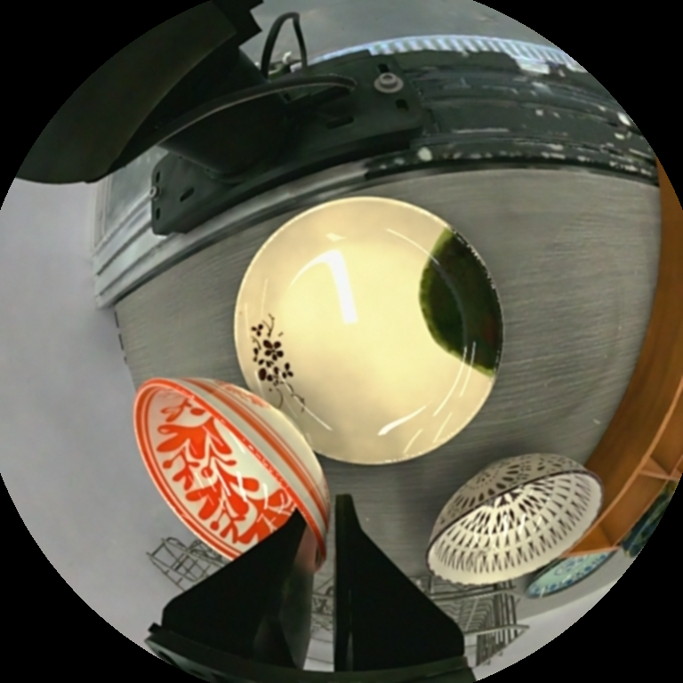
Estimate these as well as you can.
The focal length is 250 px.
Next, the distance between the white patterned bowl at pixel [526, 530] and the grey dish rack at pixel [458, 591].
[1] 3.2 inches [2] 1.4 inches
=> 1
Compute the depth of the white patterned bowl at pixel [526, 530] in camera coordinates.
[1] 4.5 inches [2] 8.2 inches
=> 1
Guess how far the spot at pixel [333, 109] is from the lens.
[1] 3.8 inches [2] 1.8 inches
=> 1
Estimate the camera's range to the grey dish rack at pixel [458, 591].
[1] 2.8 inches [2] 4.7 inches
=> 2
